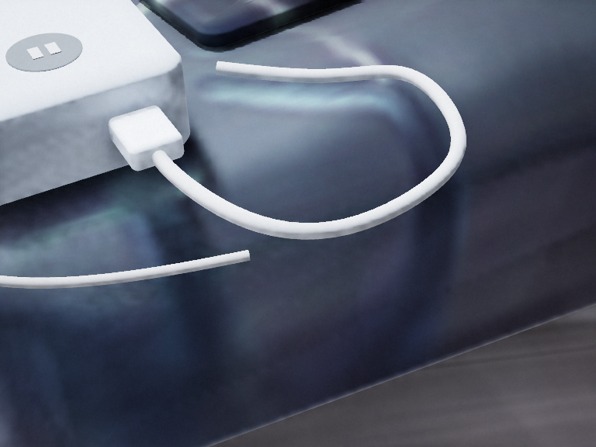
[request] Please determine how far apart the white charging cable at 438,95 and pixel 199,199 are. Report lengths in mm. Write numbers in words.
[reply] Eighty-four millimetres
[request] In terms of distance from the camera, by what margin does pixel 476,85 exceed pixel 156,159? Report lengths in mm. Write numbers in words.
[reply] Sixty-three millimetres
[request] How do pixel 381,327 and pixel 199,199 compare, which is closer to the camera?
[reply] Pixel 199,199
